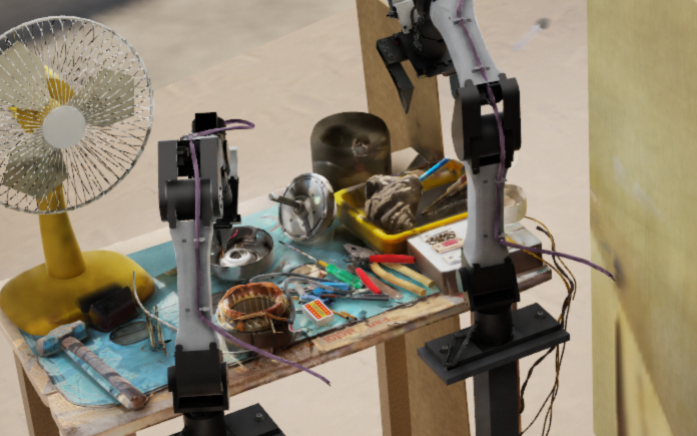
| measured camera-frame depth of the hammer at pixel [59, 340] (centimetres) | 334 |
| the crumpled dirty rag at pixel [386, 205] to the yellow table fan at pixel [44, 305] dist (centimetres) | 60 |
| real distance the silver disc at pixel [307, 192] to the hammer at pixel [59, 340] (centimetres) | 52 |
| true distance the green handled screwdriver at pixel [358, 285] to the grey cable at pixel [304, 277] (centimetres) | 10 |
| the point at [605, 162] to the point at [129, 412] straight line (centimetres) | 93 |
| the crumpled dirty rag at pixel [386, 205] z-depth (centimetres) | 352 |
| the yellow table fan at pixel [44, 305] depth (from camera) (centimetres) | 341 |
